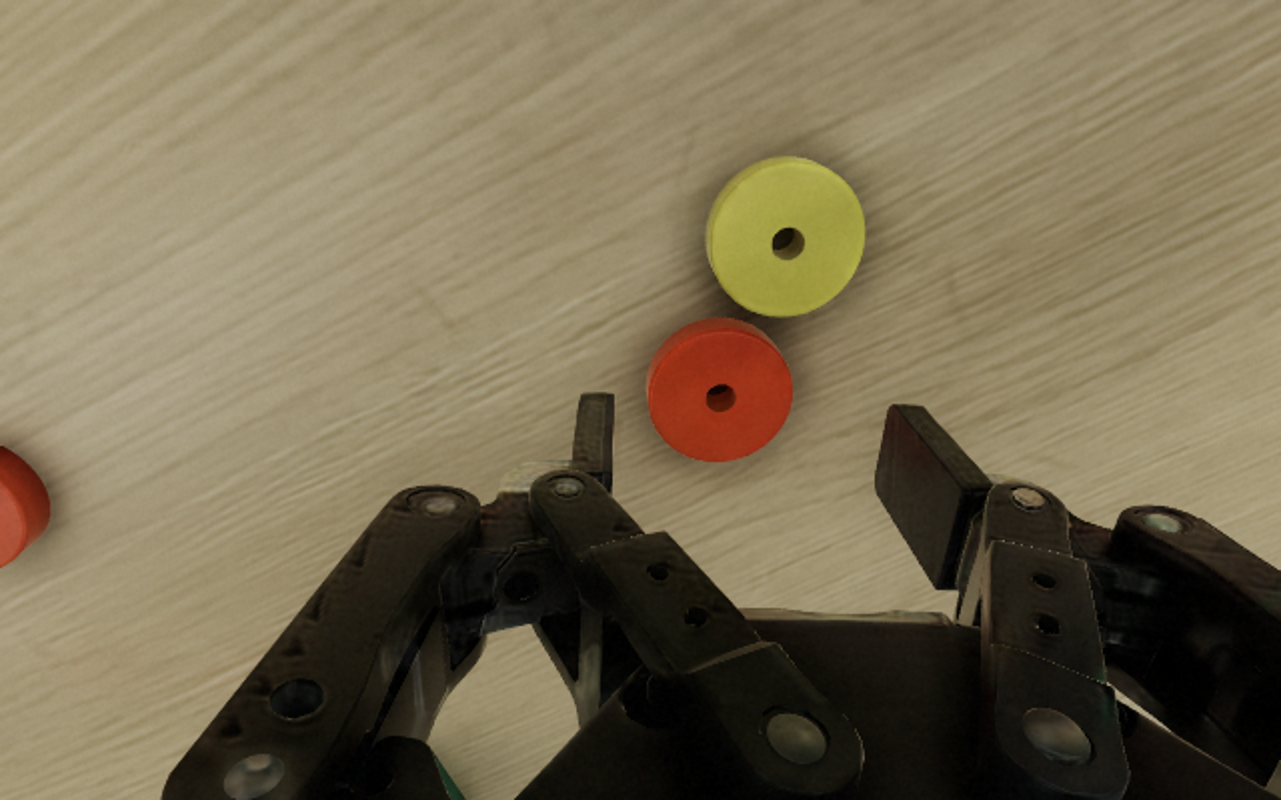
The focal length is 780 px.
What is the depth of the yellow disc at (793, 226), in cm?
17.2
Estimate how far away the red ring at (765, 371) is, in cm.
19.4
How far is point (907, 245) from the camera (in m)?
0.189
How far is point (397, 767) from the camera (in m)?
0.080
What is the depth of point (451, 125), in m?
0.173
